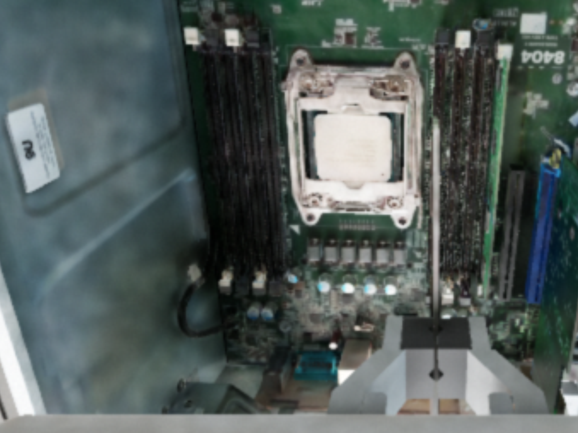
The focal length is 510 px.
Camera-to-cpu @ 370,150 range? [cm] Depth: 27.9 cm.
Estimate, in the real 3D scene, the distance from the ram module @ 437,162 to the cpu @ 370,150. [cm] About 14.9 cm, straight-line.
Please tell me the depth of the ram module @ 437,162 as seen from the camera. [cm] Roughly 13.1 cm.
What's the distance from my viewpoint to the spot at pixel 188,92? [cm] About 30.2 cm.
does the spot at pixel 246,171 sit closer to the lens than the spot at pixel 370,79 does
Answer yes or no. No.
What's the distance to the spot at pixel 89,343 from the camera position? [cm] The depth is 24.8 cm.
